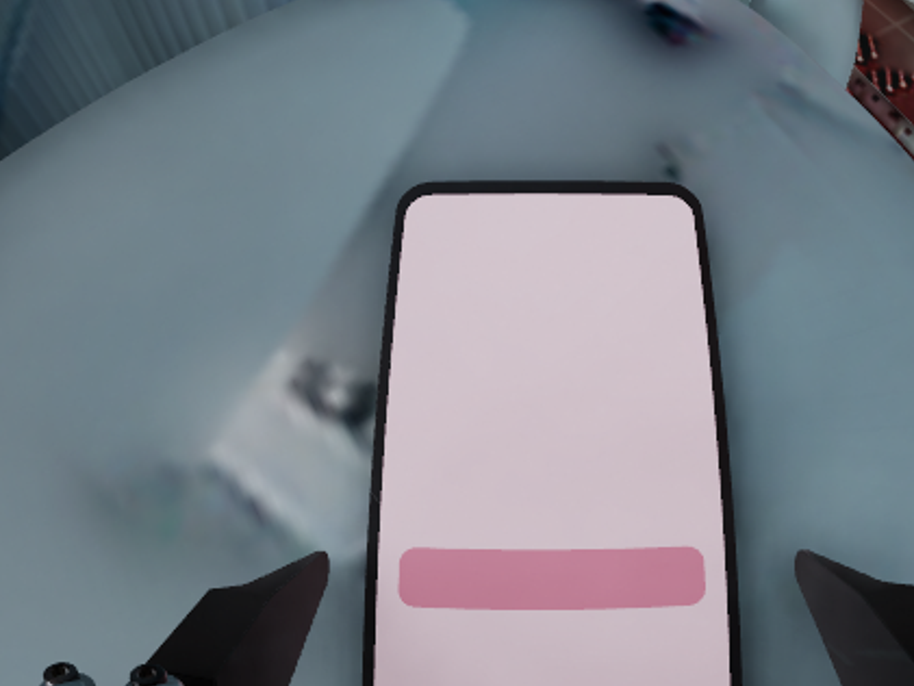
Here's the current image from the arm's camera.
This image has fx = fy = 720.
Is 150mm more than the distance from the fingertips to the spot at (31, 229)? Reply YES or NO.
NO
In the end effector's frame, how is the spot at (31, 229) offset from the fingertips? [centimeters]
left by 18.4cm, up by 7.5cm, forward by 5.6cm
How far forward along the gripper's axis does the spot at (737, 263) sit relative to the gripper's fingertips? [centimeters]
5.0cm
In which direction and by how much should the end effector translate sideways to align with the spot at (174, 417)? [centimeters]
left by 10.6cm
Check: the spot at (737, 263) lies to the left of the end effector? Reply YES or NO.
NO
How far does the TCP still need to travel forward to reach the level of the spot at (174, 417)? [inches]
0.9in
